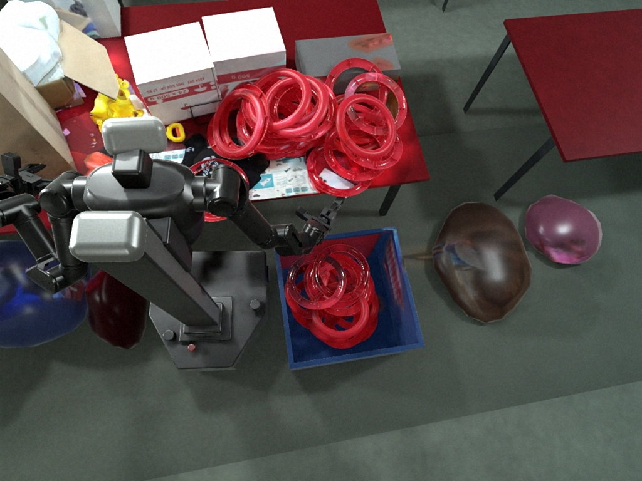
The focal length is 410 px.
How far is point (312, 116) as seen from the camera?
1791 mm

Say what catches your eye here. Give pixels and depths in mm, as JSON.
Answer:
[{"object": "printed sheet", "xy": [282, 180], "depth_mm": 1869}, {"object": "shiny purple blob", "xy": [568, 237], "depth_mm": 2511}, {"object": "shiny brown blob", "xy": [466, 248], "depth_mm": 2458}, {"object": "open brown carton", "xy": [61, 55], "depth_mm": 1830}]

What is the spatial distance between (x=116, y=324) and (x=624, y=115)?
9.134 feet

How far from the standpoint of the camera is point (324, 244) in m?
2.199

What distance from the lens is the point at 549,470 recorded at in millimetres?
2191

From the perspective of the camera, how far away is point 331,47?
6.543 ft

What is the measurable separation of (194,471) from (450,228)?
1956 mm

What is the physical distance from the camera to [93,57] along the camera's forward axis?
1841 millimetres

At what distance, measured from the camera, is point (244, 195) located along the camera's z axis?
4.121 ft

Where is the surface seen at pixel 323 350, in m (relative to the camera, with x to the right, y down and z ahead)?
(0.016, 0.621, 2.327)

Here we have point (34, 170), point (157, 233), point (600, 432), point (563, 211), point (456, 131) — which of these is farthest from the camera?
point (456, 131)

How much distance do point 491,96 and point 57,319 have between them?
3.125 m

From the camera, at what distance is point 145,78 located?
5.464 feet

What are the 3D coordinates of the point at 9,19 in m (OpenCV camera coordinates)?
(-1.307, -0.929, 1.727)

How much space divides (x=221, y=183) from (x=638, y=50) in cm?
252.0

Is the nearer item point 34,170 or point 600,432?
point 34,170

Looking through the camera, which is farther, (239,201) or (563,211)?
(563,211)

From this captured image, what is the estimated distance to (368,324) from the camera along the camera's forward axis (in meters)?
2.338
